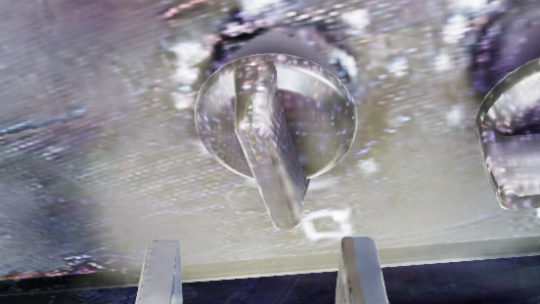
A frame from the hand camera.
I want the one farther from the camera, pixel [218, 71] or pixel [414, 261]. Pixel [414, 261]
I want the one farther from the camera, pixel [489, 152] or pixel [172, 251]. Pixel [489, 152]
I want the one farther from the camera, pixel [290, 152] or pixel [481, 292]. Pixel [481, 292]
what depth is the burner knob near [248, 109] at
Give it in cm. A rough figure will do. 15 cm
distance camera pixel [309, 68]
Give it in cm. A rough figure will do. 16 cm
How far apart, point to point, are the burner knob near [248, 109] and pixel [290, 152], in cm? A rough figure will do. 2 cm
